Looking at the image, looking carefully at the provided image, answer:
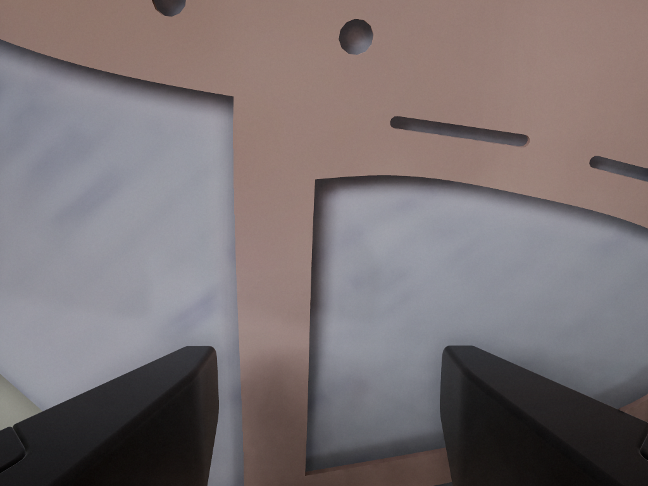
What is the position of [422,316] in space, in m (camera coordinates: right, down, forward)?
(0.015, 0.011, 0.108)

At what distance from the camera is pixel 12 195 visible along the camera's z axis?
10.4cm

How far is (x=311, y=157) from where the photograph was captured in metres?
0.097

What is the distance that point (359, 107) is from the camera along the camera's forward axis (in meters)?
0.095

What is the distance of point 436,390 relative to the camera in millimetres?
112

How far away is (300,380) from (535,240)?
0.137ft

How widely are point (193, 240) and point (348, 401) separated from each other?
0.118 feet

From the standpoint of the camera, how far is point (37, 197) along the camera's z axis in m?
0.104

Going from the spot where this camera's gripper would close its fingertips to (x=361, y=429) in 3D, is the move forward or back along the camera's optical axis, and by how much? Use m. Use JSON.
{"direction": "forward", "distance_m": 0.018}

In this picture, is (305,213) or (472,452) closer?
(472,452)

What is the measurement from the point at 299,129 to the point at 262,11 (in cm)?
1.6

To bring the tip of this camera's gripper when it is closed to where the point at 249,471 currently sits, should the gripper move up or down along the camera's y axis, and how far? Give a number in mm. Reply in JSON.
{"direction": "down", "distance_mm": 18}

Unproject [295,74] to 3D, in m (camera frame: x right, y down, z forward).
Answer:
(-0.004, -0.023, 0.094)

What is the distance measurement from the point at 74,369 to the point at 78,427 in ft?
0.180

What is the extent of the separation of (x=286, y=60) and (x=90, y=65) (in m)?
0.026

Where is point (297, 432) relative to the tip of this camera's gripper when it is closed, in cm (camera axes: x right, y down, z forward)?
(-0.5, 1.1, 1.5)

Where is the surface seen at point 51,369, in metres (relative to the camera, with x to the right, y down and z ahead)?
(-0.044, 0.020, 0.112)

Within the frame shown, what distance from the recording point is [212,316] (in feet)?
0.357

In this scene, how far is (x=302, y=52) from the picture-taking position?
0.305 feet

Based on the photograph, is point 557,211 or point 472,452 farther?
point 557,211

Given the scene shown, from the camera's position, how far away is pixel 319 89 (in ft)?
0.310

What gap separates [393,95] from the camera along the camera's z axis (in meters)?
0.095

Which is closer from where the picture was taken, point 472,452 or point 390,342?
point 472,452

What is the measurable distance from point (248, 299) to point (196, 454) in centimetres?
2.9

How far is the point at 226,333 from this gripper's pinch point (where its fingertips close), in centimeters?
2.2
